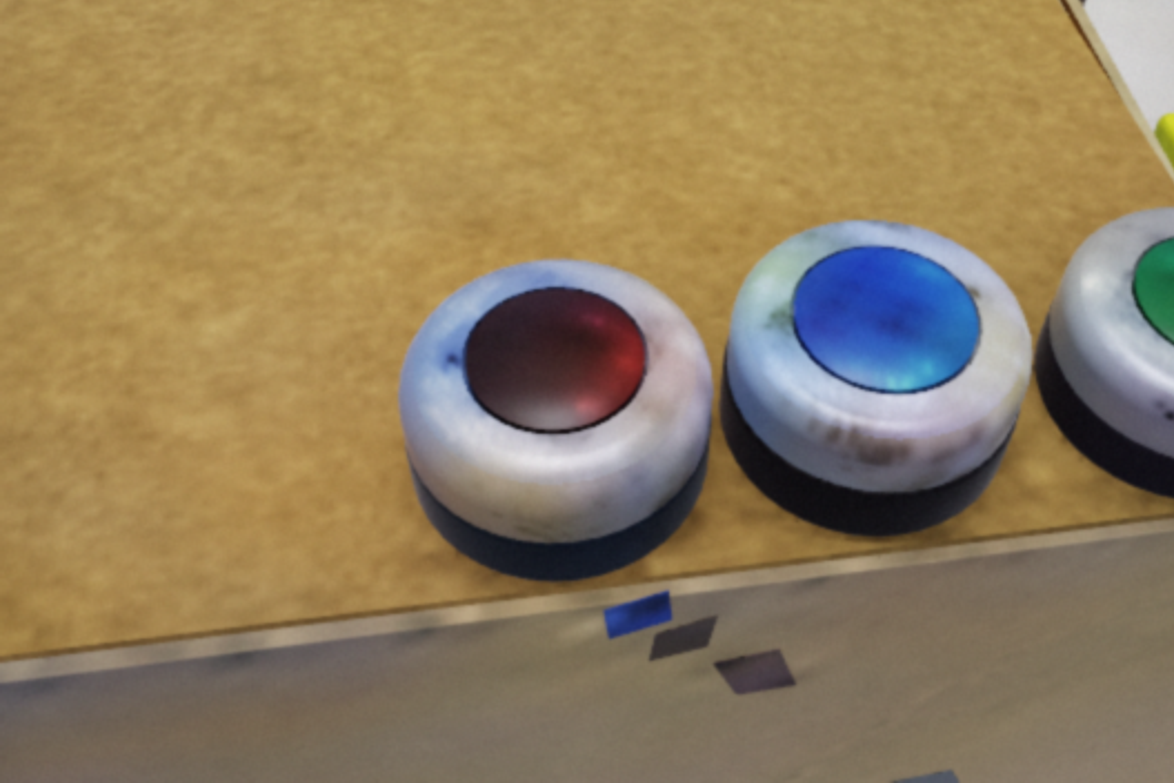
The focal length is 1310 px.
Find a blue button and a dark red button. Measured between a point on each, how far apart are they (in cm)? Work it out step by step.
Blue button: at (903, 339), depth ≈ 29.5 cm
Dark red button: at (554, 348), depth ≈ 28.8 cm
Gap across the image ≈ 7.7 cm
Depth gap = 29.5 - 28.8 = 0.7 cm
Straight-line distance = sqrt(gap across the image^2 + depth gap^2) = sqrt(7.7^2 + 0.7^2) = 7.7 cm
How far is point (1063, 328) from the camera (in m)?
0.319
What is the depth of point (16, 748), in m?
0.302
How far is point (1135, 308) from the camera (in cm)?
31.2
